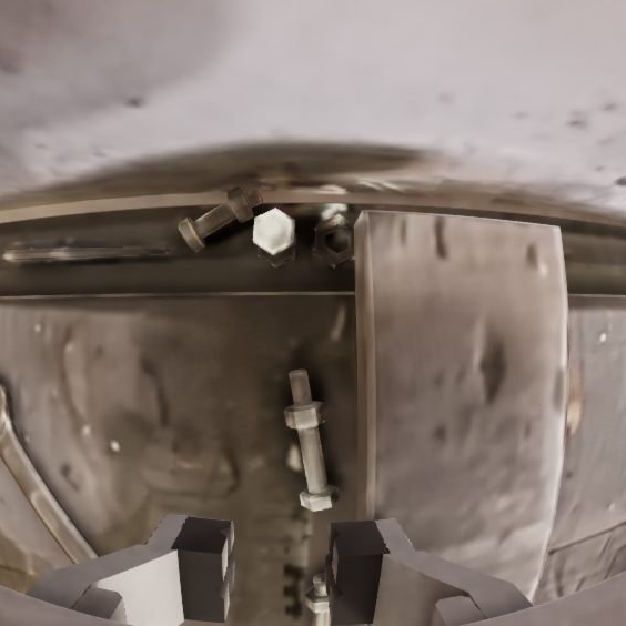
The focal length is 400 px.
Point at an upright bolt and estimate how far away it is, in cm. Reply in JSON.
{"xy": [270, 238], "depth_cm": 12.4}
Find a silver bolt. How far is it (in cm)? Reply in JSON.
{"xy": [302, 416], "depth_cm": 11.3}
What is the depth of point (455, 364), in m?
0.102
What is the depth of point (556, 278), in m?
0.104
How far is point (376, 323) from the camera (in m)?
0.103
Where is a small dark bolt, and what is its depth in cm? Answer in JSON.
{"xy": [242, 211], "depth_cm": 14.1}
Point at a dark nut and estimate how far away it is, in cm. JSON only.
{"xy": [346, 231], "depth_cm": 14.2}
